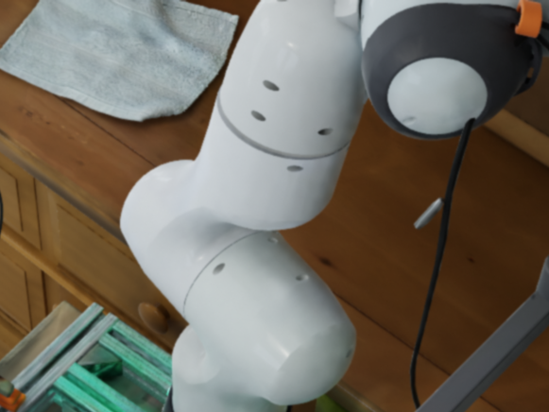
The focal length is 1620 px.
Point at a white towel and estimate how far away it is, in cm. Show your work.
Location: (73, 58)
Edges: (19, 26), (216, 75)
Size in the image = √((216 - 19)² + (75 - 26)²) = 203 px
Real size ≈ 24.6 cm
Distance = focal length · real size / size in the image = 1620 · 24.6 / 203 = 196.3 cm
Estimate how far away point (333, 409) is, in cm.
177.2
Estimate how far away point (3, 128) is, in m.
1.85
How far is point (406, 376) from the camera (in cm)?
165.2
